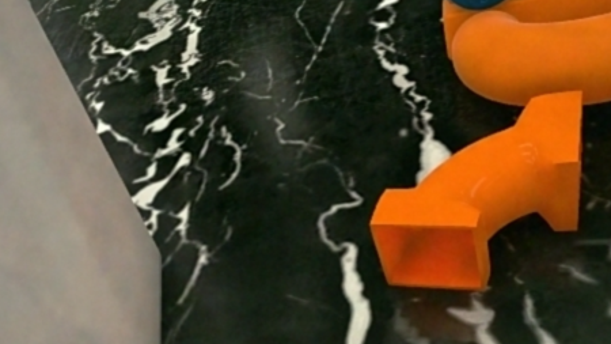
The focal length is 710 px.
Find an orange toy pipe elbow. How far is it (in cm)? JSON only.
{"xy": [526, 161], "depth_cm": 21.8}
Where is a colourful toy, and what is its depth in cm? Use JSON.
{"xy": [560, 14], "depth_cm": 26.7}
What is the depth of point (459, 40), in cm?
26.7
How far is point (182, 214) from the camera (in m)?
0.296
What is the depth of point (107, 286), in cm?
20.9
